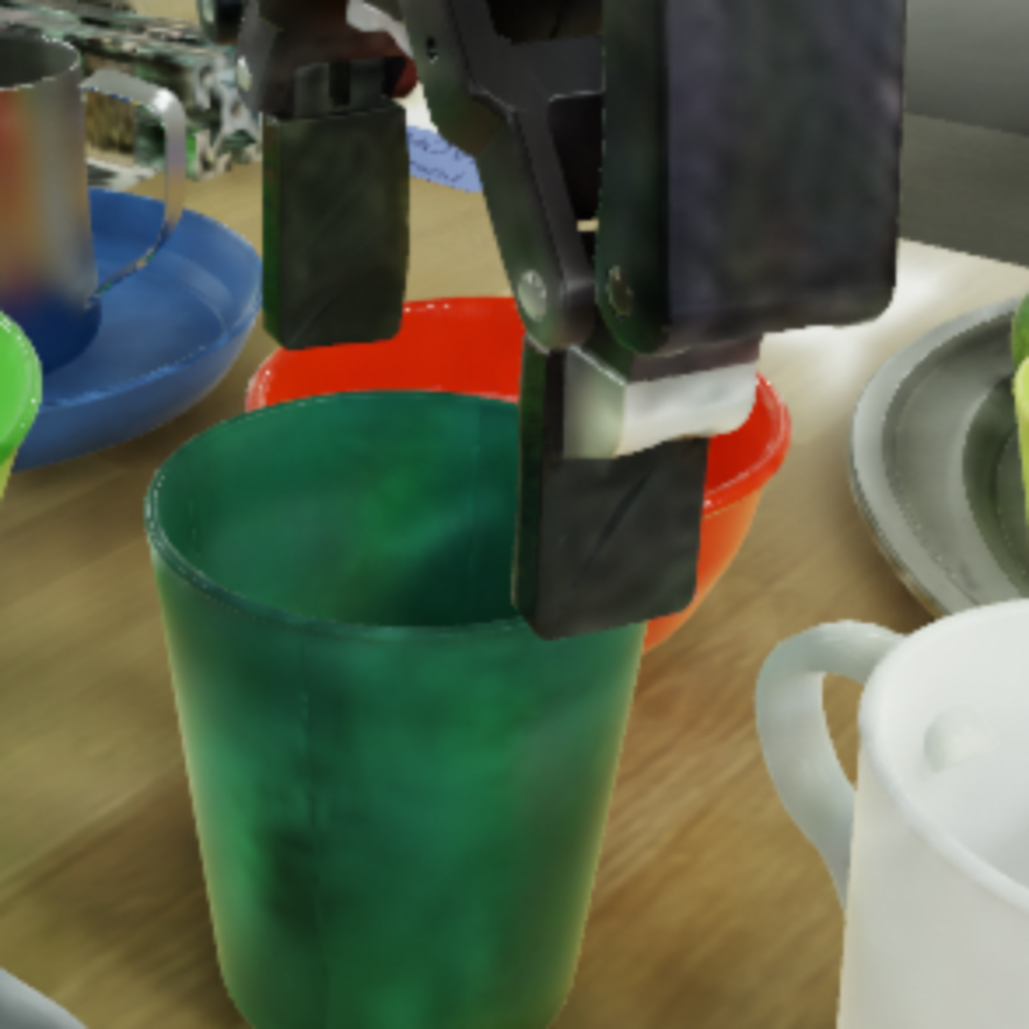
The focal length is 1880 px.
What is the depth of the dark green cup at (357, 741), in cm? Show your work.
Actual size ≈ 6.3 cm
Opposite edges: (189, 770), (633, 695)
Size in pixels = √((633 − 189)² + (770 − 695)²) = 450 px
Depth = focal length × actual size ÷ size in pixels = 1880 × 6.3 ÷ 450 = 26.3 cm
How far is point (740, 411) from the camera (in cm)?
20.4
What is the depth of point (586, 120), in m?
0.207
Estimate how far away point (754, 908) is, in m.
0.314
